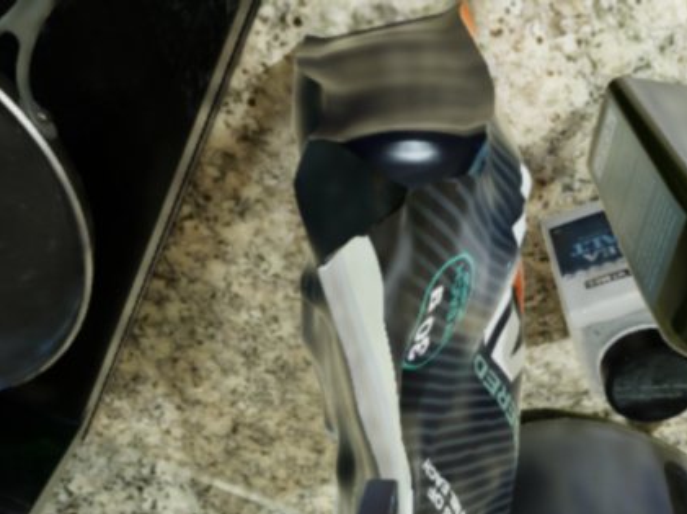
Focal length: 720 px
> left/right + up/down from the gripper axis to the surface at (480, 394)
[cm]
Left by 1.9 cm / down by 4.9 cm.
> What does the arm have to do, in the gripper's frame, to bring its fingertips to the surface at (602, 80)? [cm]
Right by 6.5 cm / up by 13.0 cm / forward by 34.8 cm.
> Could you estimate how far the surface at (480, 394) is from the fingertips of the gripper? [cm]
22.9 cm.
